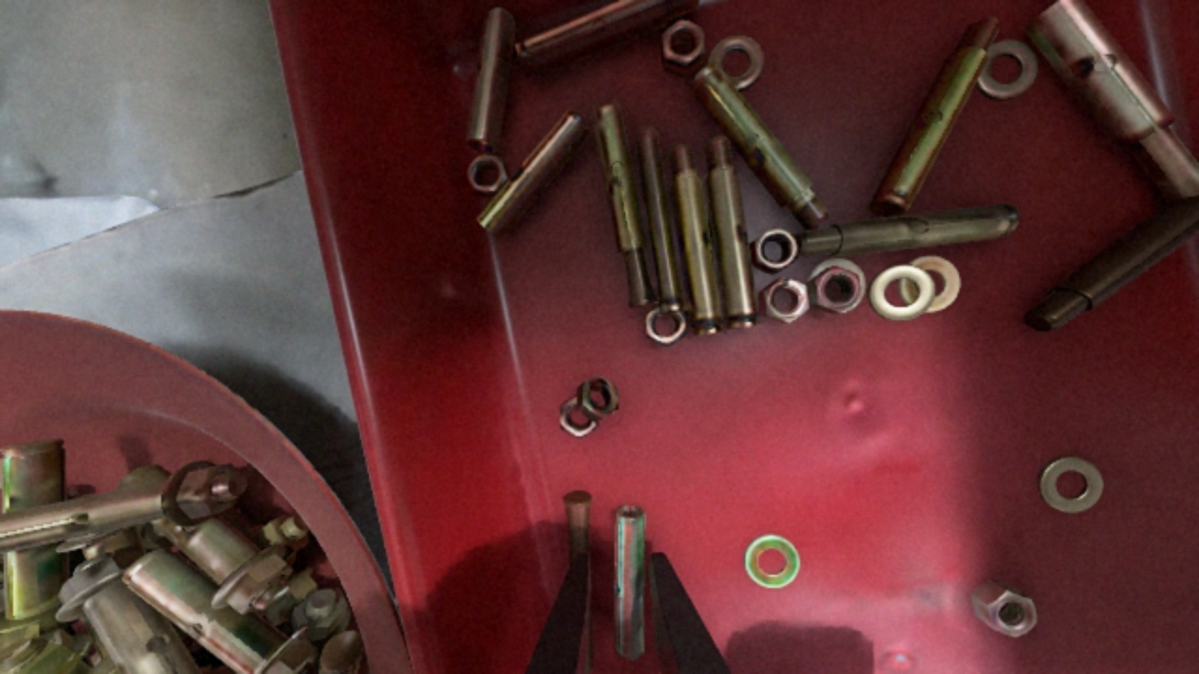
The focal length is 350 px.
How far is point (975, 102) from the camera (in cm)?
10.1
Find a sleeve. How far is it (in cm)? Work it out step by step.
Pixel: (546, 154)
Opposite edges: (487, 230), (582, 118)
Apparent size = sqrt((582 - 487)^2 + (230 - 118)^2) = 147 px
Physical size: about 4.2 cm
Depth = focal length * physical size / apparent size = 350 * 4.2 / 147 = 10.0 cm
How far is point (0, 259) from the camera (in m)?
0.207
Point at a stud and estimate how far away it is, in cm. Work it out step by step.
Pixel: (667, 266)
Opposite edges: (645, 127), (674, 312)
Apparent size = sqrt((674 - 645)^2 + (312 - 127)^2) = 187 px
Physical size: about 5.4 cm
Depth = focal length * physical size / apparent size = 350 * 5.4 / 187 = 10.1 cm
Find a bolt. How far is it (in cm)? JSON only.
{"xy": [902, 182], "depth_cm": 9.5}
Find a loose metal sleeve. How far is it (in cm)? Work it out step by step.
Pixel: (632, 543)
Opposite edges: (628, 660), (630, 516)
Apparent size = sqrt((630 - 628)^2 + (660 - 516)^2) = 144 px
Physical size: about 4.3 cm
Depth = focal length * physical size / apparent size = 350 * 4.3 / 144 = 10.5 cm
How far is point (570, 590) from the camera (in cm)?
8.9
